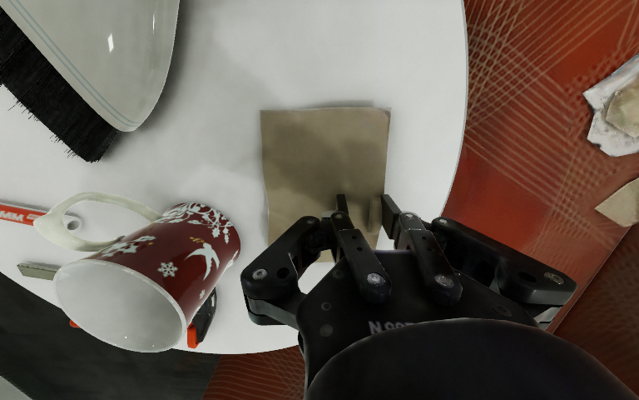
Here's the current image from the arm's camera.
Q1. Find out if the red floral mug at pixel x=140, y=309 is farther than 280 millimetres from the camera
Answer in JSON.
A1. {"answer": false}

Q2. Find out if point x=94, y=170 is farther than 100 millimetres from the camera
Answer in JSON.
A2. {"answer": true}

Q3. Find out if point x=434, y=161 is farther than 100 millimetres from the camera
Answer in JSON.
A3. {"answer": true}

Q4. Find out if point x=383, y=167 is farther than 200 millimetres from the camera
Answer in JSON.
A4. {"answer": false}

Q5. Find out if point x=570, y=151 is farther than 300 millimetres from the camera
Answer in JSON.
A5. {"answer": true}

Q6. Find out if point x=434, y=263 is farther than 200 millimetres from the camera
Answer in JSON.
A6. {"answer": false}

